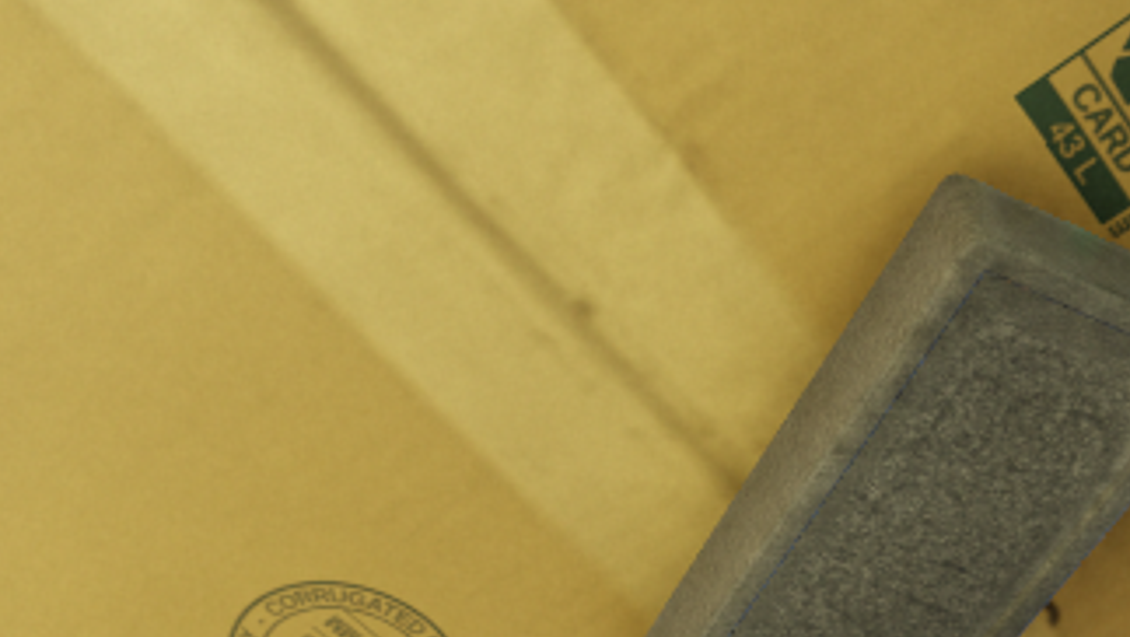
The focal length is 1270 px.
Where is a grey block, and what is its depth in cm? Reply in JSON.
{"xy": [918, 551], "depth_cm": 21.9}
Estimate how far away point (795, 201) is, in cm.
21.9
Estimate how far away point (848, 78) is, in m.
0.208
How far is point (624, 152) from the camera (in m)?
0.215
